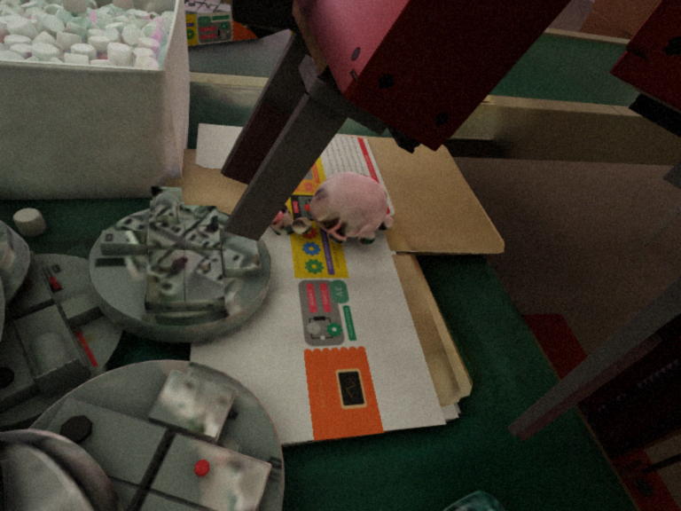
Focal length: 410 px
Estimate depth: the pink plush toy located at (332,200). Measure in millimeters. Leave out the unit.
314
Please determine how far apart the pink plush toy located at (332,200) and the spot at pixel (309,121) are. Measure in millimeters. Leave out the unit.
135
Which one is deeper in the image, the spot at pixel (21,255) or the spot at pixel (435,59)?
spot at pixel (21,255)
How far are the grey round disc located at (164,253) and the spot at pixel (51,261) from each other in millimeters? Leave out the unit.
87
Under 80 mm from the camera, the spot at pixel (148,398)? Write 1 for yes and 0 for no.
0
the depth at the grey round disc located at (164,253) in millimeters? Leave out the unit.
252
